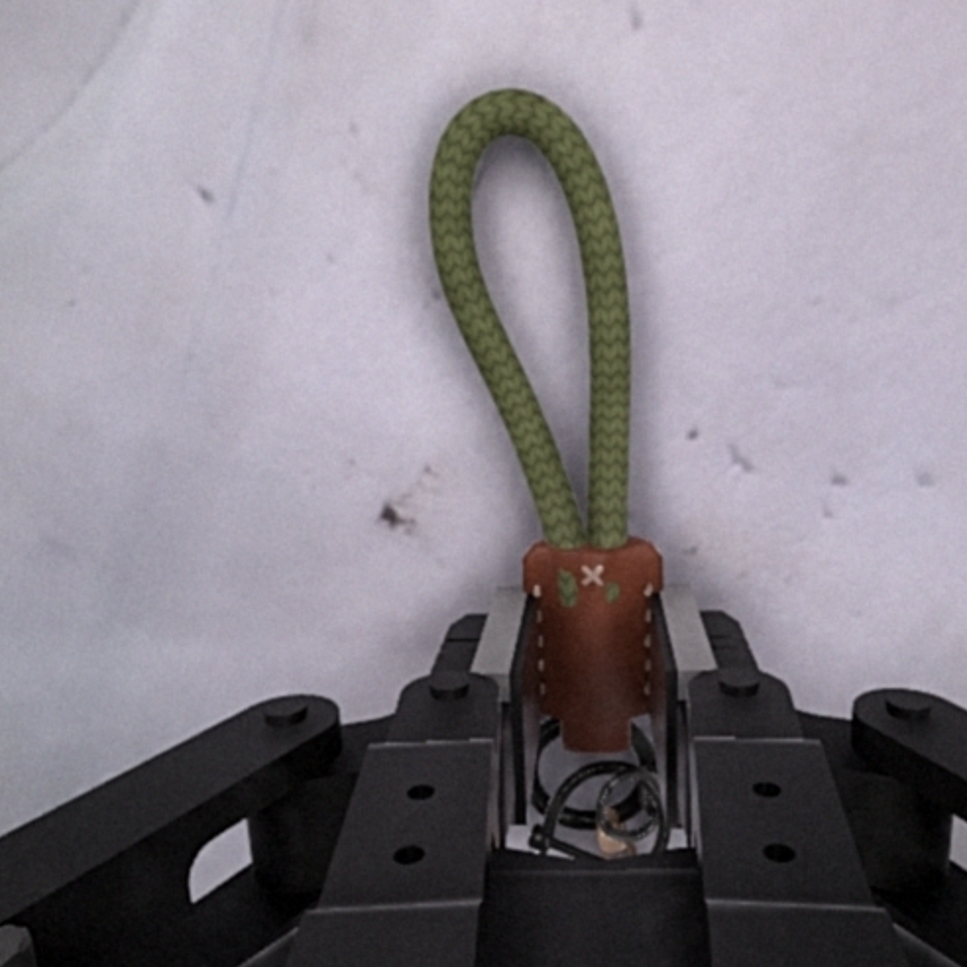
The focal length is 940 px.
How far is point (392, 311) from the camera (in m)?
0.149
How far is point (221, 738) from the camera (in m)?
0.104
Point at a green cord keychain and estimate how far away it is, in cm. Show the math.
Location: (598, 588)
Edge pixels: (501, 88), (623, 848)
Span in the image = √((623 - 501)² + (848 - 88)²) = 770 px
Physical span ≈ 12.8 cm
Distance from the camera = focal length · physical span / span in the image = 940 · 12.8 / 770 = 15.6 cm
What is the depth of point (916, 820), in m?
0.102
